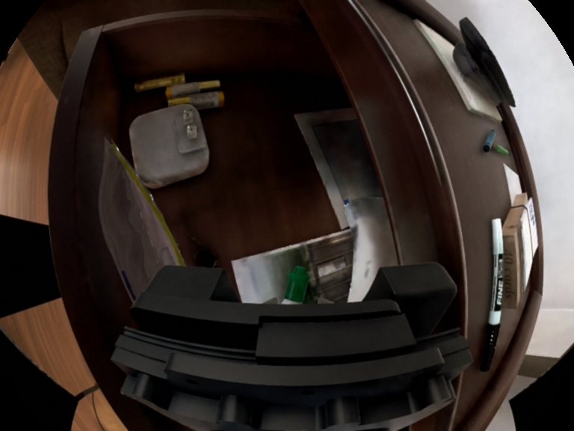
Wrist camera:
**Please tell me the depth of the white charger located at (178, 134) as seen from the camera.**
around 0.14m

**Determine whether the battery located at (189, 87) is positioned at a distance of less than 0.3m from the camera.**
yes

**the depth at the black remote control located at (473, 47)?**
around 0.11m

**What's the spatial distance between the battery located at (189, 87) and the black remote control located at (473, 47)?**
around 0.27m

